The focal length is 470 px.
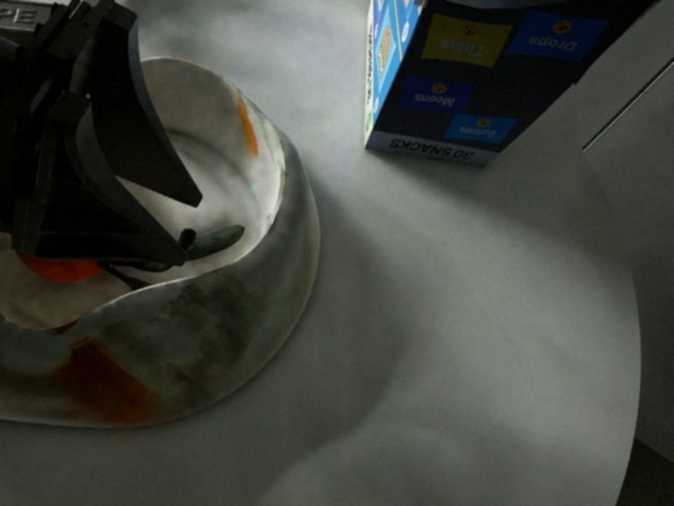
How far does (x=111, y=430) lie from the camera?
0.341 meters

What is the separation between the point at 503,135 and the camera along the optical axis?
492 millimetres

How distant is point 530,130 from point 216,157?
39.3 cm

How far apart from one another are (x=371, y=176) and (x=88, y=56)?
12.72 inches

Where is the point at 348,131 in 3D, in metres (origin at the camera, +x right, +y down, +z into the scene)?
(0.013, -0.138, 0.527)

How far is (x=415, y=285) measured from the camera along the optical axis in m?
0.452

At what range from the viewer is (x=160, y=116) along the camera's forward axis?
0.460m

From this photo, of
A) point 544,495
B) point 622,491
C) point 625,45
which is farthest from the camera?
point 622,491

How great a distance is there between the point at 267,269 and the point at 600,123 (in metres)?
0.833

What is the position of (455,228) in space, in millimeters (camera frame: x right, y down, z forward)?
(125, -26, 495)

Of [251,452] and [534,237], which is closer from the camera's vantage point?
[251,452]

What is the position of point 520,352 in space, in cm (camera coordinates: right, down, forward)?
(17.5, 9.5, 44.2)

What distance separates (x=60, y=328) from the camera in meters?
0.284

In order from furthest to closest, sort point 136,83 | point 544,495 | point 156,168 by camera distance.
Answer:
point 544,495 → point 156,168 → point 136,83

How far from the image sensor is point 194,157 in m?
0.464

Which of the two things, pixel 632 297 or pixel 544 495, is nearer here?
pixel 544 495

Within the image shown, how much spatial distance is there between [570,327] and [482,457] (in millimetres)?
167

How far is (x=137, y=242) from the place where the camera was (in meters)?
0.264

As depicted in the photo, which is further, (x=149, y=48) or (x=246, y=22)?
(x=246, y=22)

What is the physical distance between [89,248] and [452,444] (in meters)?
0.312

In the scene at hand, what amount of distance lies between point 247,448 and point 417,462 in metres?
0.136

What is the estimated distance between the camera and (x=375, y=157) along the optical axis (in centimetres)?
51.7

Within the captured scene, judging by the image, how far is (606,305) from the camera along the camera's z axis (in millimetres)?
490
